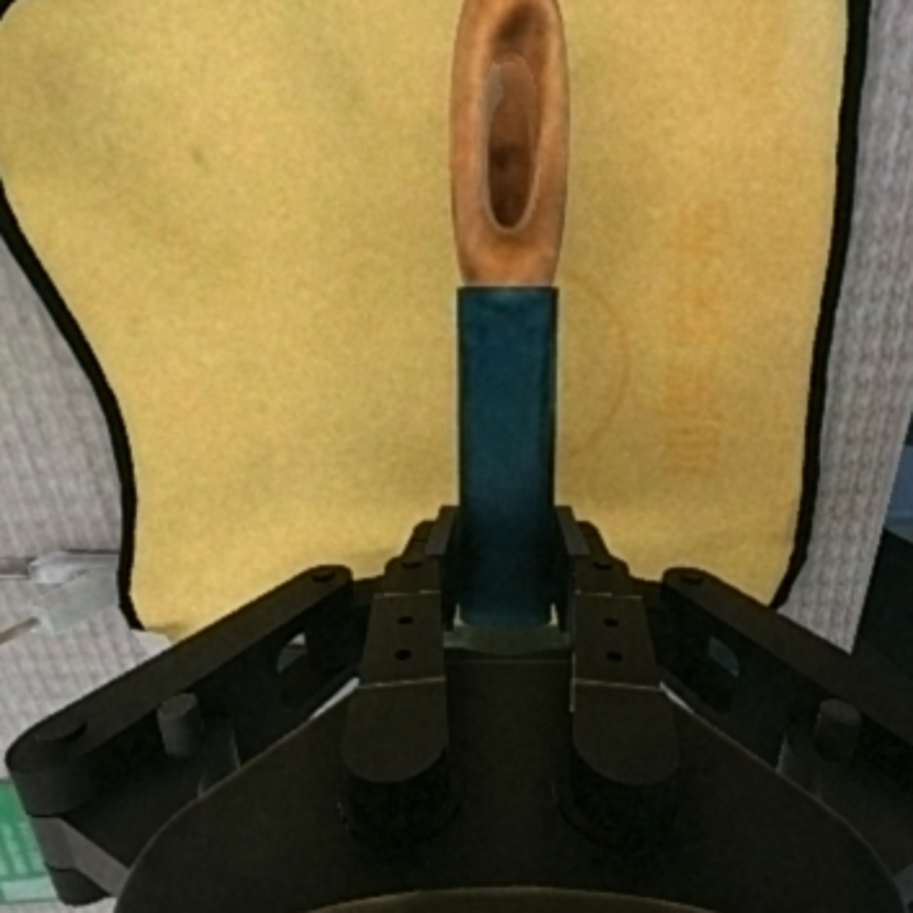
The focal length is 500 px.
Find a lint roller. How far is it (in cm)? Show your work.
Position in the image: (519, 194)
Opposite edges: (457, 290), (559, 290)
Size in the image = 559 − 457 = 102 px
Physical size ≈ 2.6 cm
Distance = focal length × physical size ÷ size in the image = 500 × 2.6 ÷ 102 = 12.7 cm
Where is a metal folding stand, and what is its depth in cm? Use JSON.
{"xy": [99, 591], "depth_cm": 19.7}
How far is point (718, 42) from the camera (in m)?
0.16
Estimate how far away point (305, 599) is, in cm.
9.9
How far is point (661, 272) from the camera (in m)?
0.19
